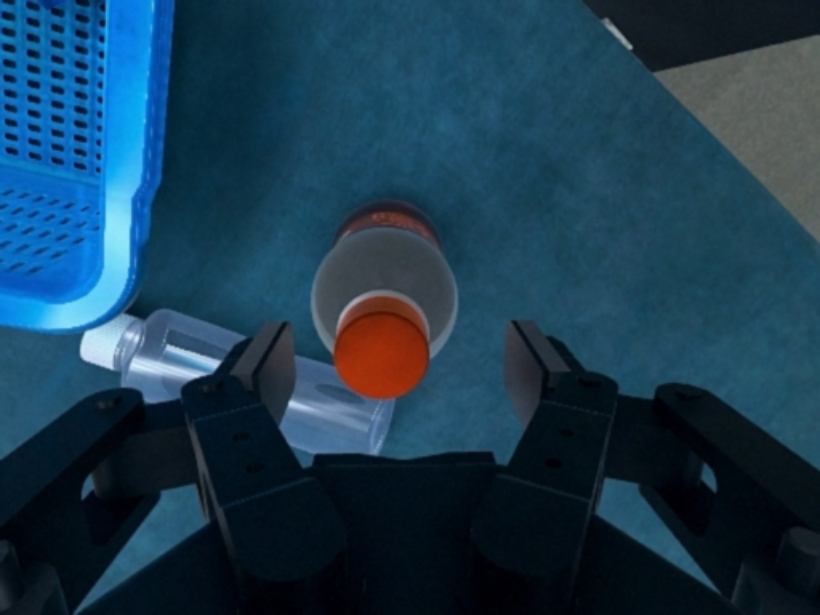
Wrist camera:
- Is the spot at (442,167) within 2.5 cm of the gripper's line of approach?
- Nope
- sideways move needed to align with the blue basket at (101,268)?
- Left: 11.6 cm
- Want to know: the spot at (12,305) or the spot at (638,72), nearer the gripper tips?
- The spot at (12,305)
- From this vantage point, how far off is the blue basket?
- 19.9 cm
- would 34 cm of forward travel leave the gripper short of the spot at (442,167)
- Nope
